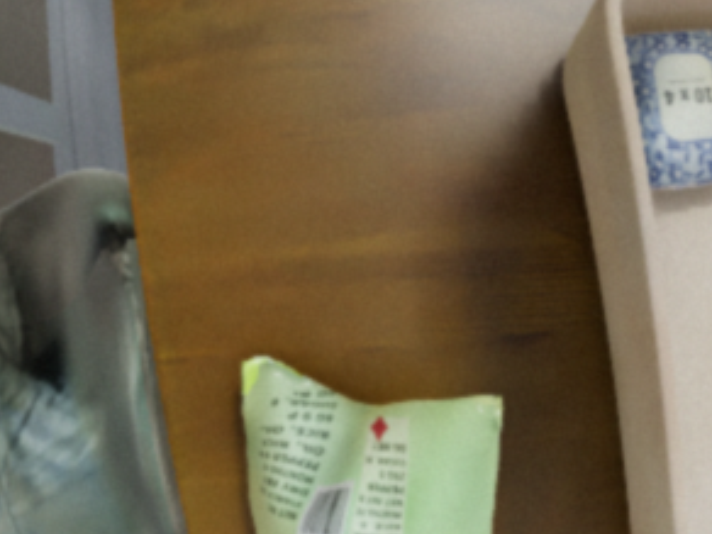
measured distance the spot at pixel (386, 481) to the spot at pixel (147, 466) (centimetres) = 13
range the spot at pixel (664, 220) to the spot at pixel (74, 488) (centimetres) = 39
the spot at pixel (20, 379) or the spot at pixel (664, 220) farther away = spot at pixel (20, 379)
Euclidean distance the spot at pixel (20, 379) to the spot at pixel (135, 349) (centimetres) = 22
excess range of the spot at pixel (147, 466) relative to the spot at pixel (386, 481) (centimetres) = 7
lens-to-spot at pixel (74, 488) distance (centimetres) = 43
